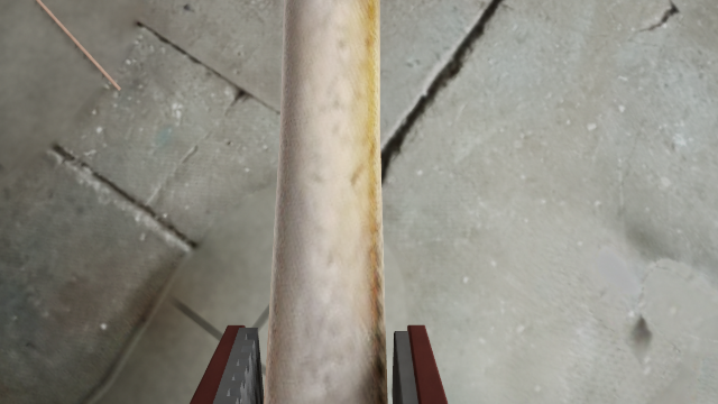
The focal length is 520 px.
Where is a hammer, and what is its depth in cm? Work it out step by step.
Location: (313, 221)
Endpoints: (275, 201), (381, 201)
Size in pixels = 381 − 275 = 106 px
Physical size ≈ 2.3 cm
Depth = focal length × physical size / size in pixels = 520 × 2.3 / 106 = 11.3 cm
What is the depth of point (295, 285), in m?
0.11
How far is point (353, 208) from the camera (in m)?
0.11
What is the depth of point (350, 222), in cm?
11.0
